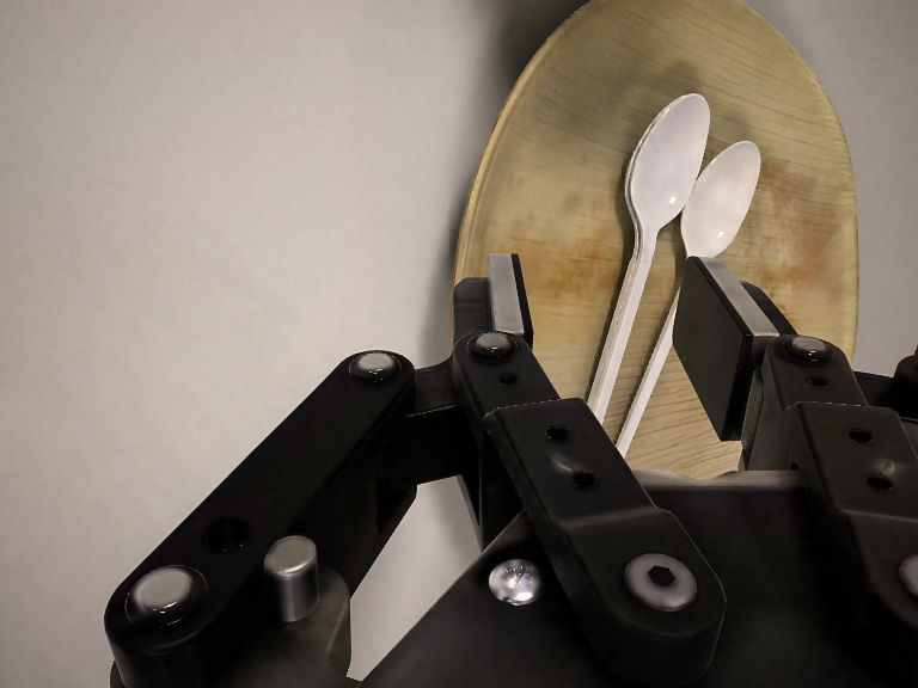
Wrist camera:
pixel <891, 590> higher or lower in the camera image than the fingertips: lower
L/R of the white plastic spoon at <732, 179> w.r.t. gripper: right
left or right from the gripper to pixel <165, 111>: left
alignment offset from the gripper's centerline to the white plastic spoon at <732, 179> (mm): 93 right and 32 down
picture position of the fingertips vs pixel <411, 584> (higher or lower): higher
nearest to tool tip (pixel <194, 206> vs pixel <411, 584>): pixel <194, 206>
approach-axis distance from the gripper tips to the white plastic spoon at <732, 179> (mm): 178
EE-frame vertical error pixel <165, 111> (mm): 26 up
